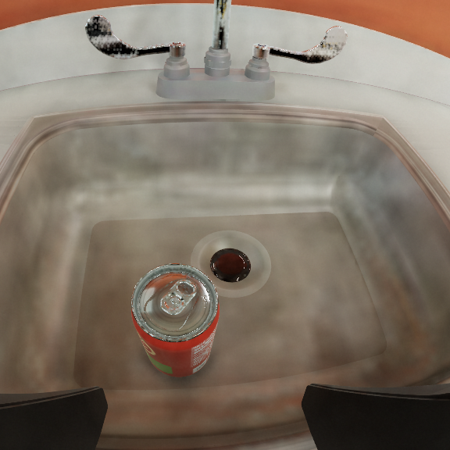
sideways offset of the faucet handle located at (119, 48) from fingertips = 9.0 cm to the left
the faucet spout located at (218, 33) above/below tool axis (wrist cam) = 21.1 cm up
sideways move to the faucet spout located at (218, 33) = 2.2 cm to the right
the faucet handle located at (119, 48) above/below tool axis (wrist cam) = 19.2 cm up
the red can located at (176, 317) left or right of hand = left
the spot at pixel (327, 224) lateral position vs fingertips = 16.7 cm to the right
